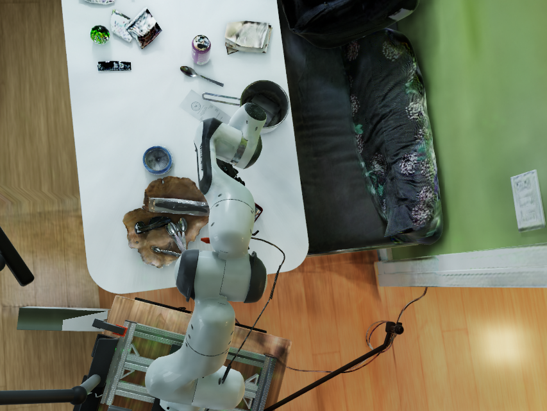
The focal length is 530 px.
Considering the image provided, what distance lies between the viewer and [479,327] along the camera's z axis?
8.876 ft

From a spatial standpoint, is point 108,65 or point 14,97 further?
point 14,97

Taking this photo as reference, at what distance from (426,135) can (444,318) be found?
43.23 inches

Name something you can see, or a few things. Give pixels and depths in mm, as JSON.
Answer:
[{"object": "steel pot", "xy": [270, 93], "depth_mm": 1928}, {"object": "blue ring", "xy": [144, 161], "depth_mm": 1814}, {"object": "flowered bolster", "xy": [369, 70], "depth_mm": 2112}, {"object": "stacked rectangular sheets", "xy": [252, 39], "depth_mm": 1951}, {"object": "dark strip", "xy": [109, 66], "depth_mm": 1870}, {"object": "brown wooden tray", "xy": [170, 186], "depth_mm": 1815}]

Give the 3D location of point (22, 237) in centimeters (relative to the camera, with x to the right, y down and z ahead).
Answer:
(-113.0, 14.3, 244.5)

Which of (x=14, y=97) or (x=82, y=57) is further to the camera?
(x=14, y=97)

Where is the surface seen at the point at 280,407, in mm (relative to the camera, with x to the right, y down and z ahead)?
(34, 949, 2504)

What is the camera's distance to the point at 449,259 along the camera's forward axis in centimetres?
195.9

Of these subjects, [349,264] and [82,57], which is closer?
[82,57]

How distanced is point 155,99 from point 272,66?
442mm

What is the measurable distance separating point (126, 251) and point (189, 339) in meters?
0.655

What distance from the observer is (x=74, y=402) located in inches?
53.69

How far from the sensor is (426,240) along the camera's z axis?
207.1cm

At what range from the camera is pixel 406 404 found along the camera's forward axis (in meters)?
2.594

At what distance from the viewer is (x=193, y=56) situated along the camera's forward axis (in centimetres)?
186.7

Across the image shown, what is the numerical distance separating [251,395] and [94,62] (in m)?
1.247

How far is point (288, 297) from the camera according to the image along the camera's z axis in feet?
8.470

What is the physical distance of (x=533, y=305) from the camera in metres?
2.767
